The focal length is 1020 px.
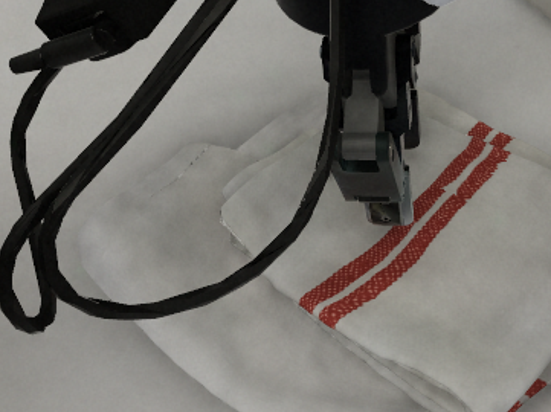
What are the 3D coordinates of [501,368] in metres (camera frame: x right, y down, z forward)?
(0.102, 0.073, 0.461)

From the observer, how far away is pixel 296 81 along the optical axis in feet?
2.10

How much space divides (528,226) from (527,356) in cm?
7.1

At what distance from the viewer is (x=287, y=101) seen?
0.63 m

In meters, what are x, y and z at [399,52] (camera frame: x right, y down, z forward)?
(0.049, -0.061, 0.404)

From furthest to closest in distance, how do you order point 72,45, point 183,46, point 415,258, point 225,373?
point 415,258 > point 225,373 > point 72,45 > point 183,46

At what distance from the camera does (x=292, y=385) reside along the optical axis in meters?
0.48

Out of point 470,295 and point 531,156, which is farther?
point 531,156

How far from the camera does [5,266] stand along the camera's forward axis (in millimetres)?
307

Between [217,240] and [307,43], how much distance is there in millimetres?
179

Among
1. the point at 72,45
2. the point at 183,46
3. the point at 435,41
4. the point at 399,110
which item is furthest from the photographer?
the point at 435,41

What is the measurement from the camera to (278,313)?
512mm

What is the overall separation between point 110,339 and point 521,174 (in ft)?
0.75

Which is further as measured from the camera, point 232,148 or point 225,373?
point 232,148

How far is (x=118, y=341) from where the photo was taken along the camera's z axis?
1.742 ft

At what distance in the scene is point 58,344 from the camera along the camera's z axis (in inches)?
20.99

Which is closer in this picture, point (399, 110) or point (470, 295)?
point (399, 110)

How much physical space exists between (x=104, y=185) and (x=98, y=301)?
286 mm

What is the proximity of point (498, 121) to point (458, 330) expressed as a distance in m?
0.17

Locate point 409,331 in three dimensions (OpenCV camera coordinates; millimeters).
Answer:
(62, 58, 475)

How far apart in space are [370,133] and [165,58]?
10.3 centimetres

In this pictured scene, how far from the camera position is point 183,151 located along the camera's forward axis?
23.03 inches

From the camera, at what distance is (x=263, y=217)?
51.7 cm
